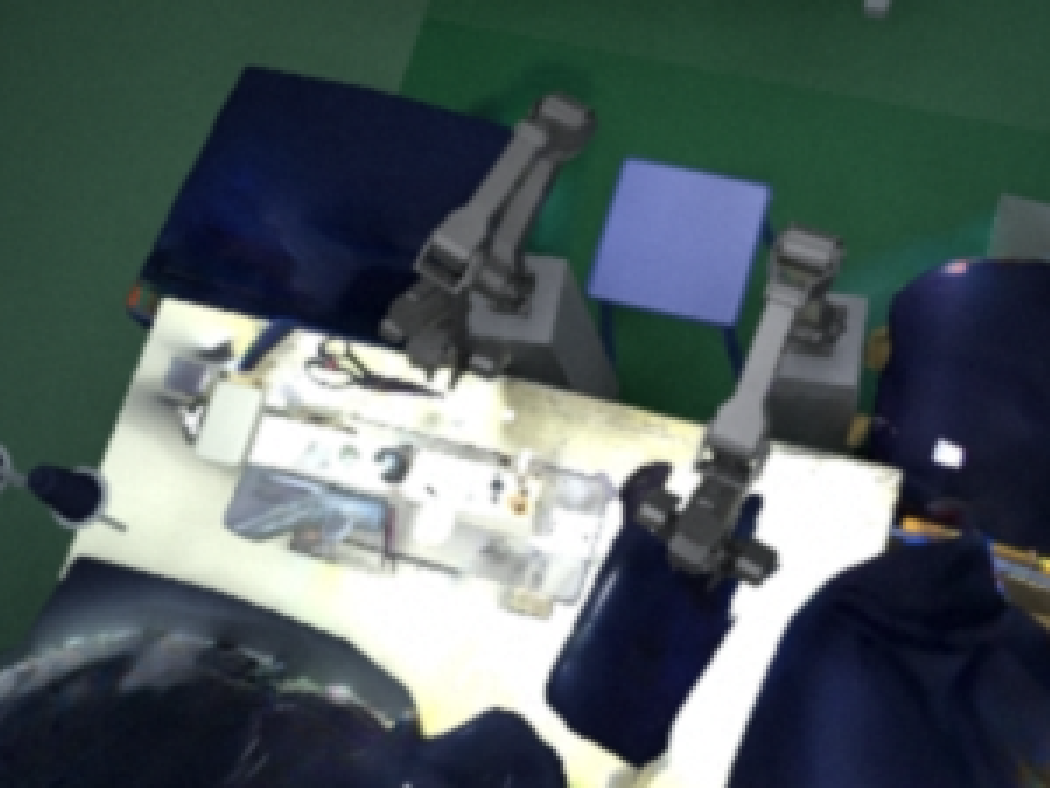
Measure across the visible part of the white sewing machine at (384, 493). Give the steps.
Real span ≈ 53.8 cm
Edges: (192, 449), (563, 535)
Apparent span = √((563 − 192)² + (535 − 449)²) = 381 px
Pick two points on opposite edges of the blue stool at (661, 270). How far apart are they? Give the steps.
Real span ≈ 26.9 cm
Edges: (595, 257), (748, 288)
Apparent span = √((748 − 595)² + (288 − 257)²) = 156 px
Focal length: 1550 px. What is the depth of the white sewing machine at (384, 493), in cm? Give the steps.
Distance from the camera = focal length × real span ÷ apparent span = 1550 × 53.8 ÷ 381 = 218.9 cm
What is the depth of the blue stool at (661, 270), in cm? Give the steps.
Distance from the camera = focal length × real span ÷ apparent span = 1550 × 26.9 ÷ 156 = 267.3 cm
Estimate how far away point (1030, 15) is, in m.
3.163
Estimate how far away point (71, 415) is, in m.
3.218
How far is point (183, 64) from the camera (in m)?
3.441
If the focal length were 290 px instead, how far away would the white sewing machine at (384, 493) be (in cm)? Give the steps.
Distance from the camera = focal length × real span ÷ apparent span = 290 × 53.8 ÷ 381 = 41.0 cm
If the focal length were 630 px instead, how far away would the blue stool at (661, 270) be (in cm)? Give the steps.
Distance from the camera = focal length × real span ÷ apparent span = 630 × 26.9 ÷ 156 = 108.6 cm
